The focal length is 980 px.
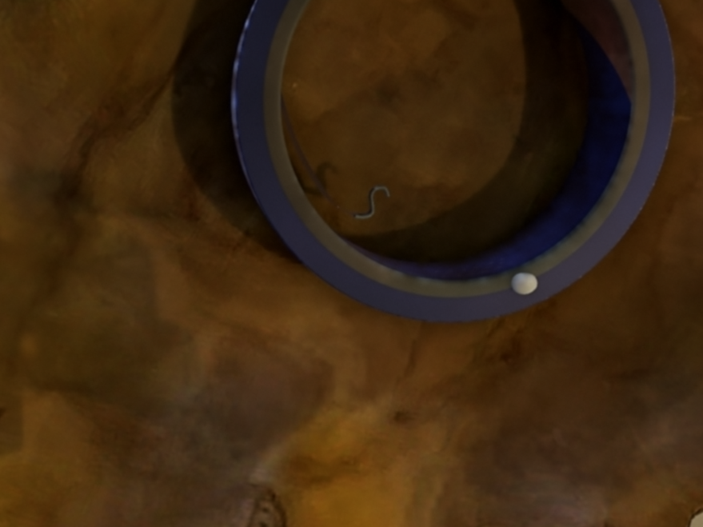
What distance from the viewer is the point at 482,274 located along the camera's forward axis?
0.218m

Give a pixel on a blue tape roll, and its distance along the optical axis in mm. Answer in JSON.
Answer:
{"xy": [609, 161], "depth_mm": 221}

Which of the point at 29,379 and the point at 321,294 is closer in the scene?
the point at 29,379

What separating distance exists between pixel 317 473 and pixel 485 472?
4.3 centimetres

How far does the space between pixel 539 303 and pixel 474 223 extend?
2.5 centimetres

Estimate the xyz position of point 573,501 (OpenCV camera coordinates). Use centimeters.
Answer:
(5.0, 5.4, 22.5)

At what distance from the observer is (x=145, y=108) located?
221 millimetres

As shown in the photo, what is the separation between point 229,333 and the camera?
234mm

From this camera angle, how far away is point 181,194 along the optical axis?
9.06 inches

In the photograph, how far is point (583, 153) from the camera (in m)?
0.237

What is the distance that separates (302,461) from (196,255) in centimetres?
5.5

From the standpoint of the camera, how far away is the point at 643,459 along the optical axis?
0.752 feet

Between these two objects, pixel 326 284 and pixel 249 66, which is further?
pixel 326 284

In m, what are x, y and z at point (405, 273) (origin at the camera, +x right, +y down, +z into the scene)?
(0.012, 0.002, 0.213)

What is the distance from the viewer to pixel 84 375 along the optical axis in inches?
8.81

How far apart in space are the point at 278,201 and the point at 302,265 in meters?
0.034

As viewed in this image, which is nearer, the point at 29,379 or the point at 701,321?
the point at 29,379

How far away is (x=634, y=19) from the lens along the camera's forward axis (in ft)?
0.693
